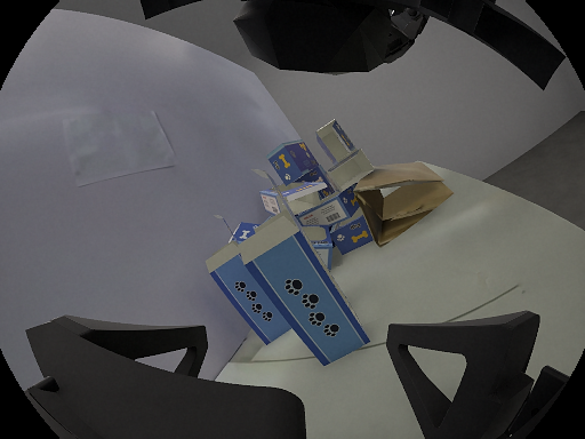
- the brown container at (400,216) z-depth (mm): 553
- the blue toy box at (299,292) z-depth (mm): 232
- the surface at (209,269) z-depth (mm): 352
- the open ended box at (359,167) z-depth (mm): 727
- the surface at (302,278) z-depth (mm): 231
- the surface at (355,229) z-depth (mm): 546
